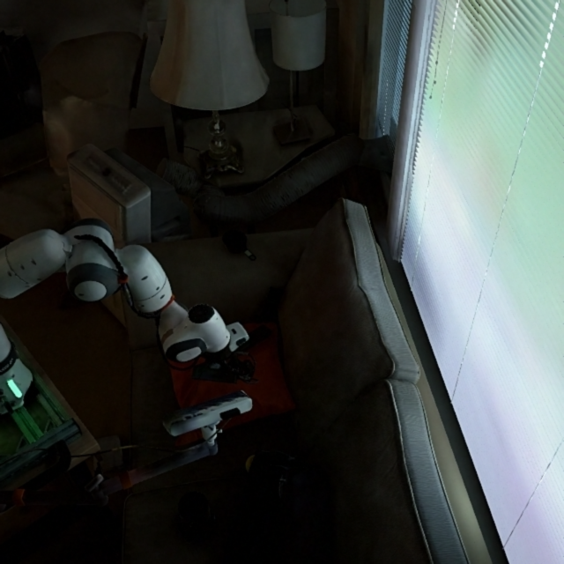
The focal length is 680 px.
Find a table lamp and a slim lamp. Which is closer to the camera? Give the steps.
Table lamp: at (196, 44), depth ≈ 242.9 cm
Slim lamp: at (302, 40), depth ≈ 269.5 cm
Compare the depths: 242.9 < 269.5
Closer to the camera: table lamp
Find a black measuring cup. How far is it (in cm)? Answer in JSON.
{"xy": [231, 237], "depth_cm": 243.2}
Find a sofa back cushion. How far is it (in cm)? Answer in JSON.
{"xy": [410, 515], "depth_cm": 152.7}
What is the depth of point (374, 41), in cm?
277.4
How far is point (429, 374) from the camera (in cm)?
224.9
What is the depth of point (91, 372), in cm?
289.0
